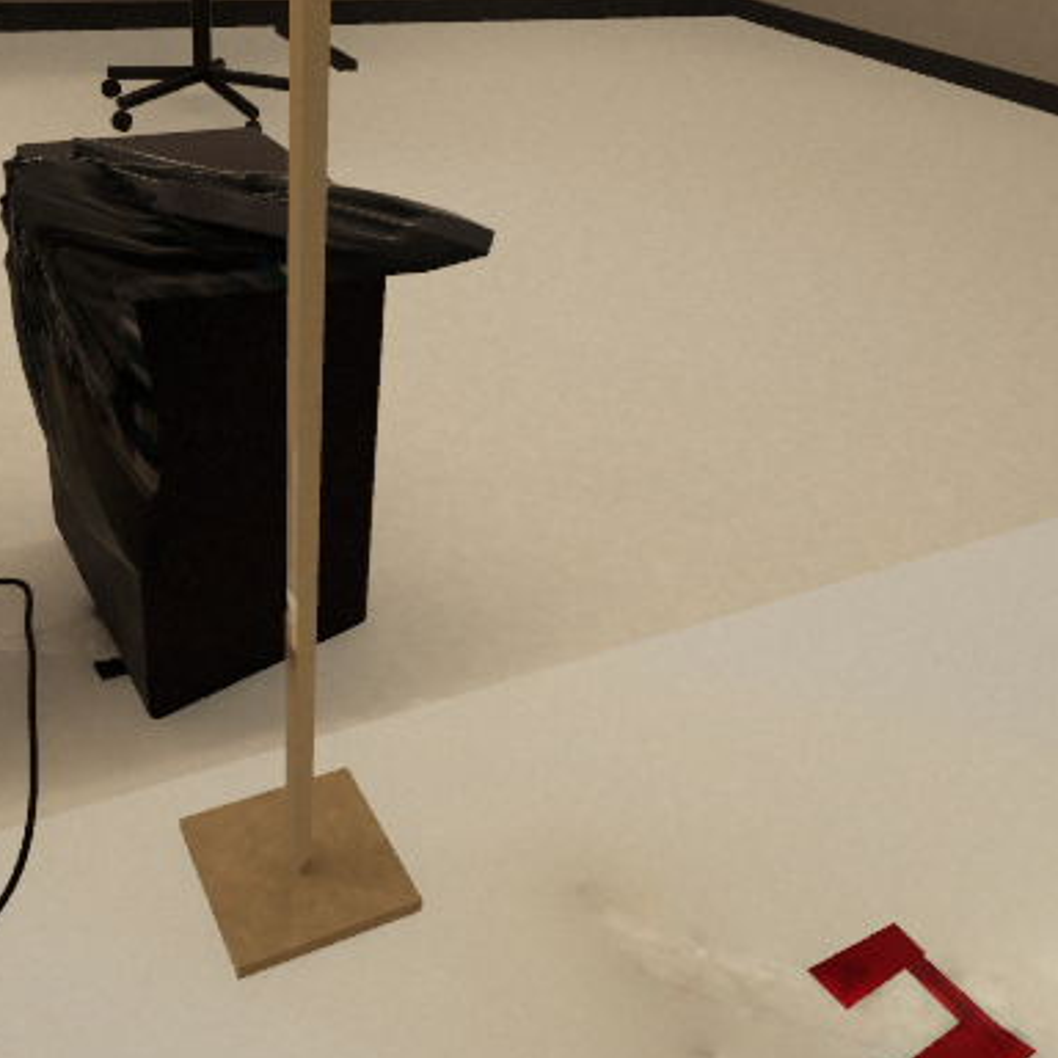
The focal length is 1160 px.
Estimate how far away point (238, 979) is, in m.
1.013
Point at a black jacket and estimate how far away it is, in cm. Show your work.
Position in the image: (81, 216)
Edge pixels: (144, 154), (144, 555)
Apparent span = 555 − 154 = 401 px
Real span ≈ 39.4 cm
Depth = focal length × real span / apparent span = 1160 × 39.4 / 401 = 114.0 cm
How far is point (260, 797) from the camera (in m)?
1.173
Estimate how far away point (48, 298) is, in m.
1.126
